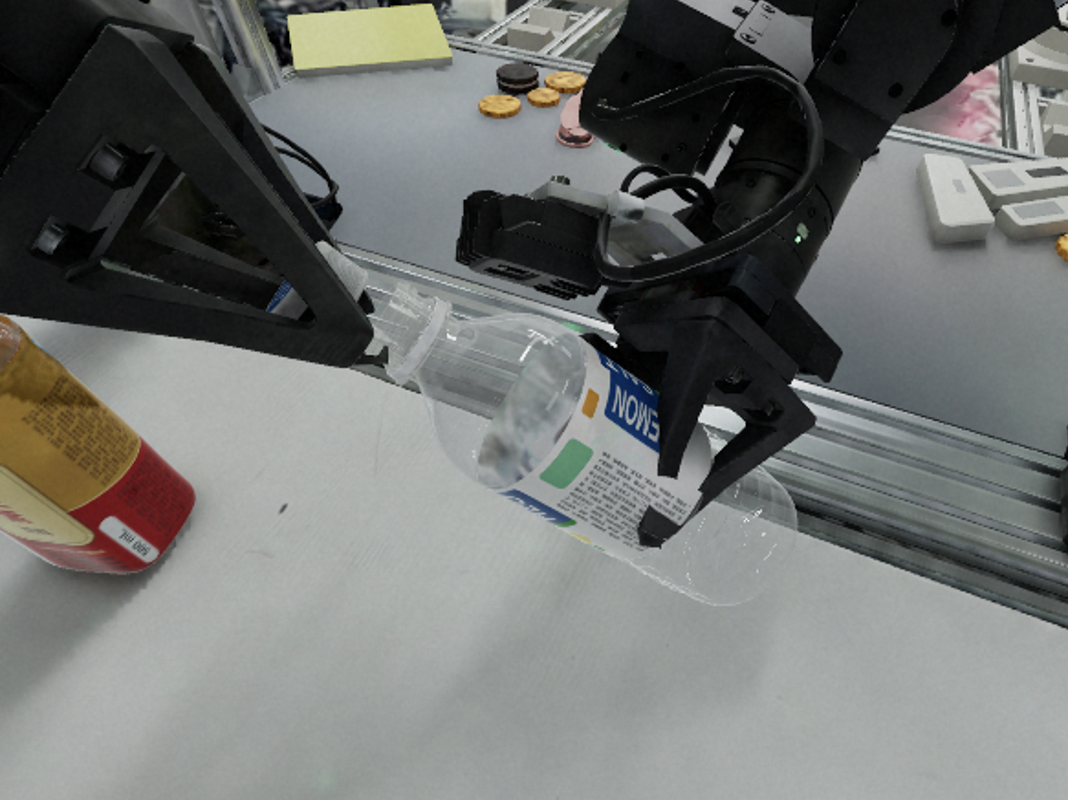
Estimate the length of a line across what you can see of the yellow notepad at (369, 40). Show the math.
True size ≈ 19.2 cm
Opposite edges: (291, 47), (443, 34)
Size in the image = √((443 − 291)² + (47 − 34)²) = 153 px
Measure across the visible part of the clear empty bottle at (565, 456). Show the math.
True size ≈ 6.3 cm
Opposite edges: (527, 510), (627, 371)
Size in the image = √((627 − 527)² + (510 − 371)²) = 171 px
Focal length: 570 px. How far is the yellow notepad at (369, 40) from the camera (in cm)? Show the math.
Depth = focal length × true size ÷ size in the image = 570 × 19.2 ÷ 153 = 71.5 cm
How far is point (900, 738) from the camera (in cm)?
29.4
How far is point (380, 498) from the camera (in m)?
0.367
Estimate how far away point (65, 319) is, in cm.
13.0
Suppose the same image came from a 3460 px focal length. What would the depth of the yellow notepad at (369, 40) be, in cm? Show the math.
Depth = focal length × true size ÷ size in the image = 3460 × 19.2 ÷ 153 = 434.2 cm
